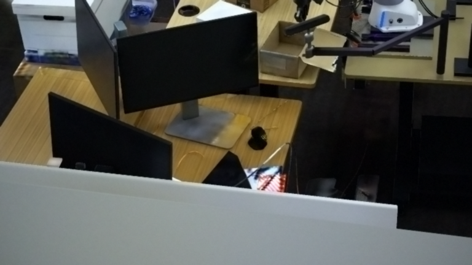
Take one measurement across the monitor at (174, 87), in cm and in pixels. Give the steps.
True span ~ 52.7 cm
Edges: (122, 94), (258, 78)
Apparent span = sqrt((258 - 122)**2 + (94 - 78)**2) = 137 px
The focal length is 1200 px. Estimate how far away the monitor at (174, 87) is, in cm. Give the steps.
Depth = focal length * true span / apparent span = 1200 * 52.7 / 137 = 461.6 cm
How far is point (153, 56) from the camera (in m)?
4.35
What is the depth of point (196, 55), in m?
4.41
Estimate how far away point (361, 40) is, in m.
4.94
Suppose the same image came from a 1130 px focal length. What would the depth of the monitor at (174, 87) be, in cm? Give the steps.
Depth = focal length * true span / apparent span = 1130 * 52.7 / 137 = 434.7 cm
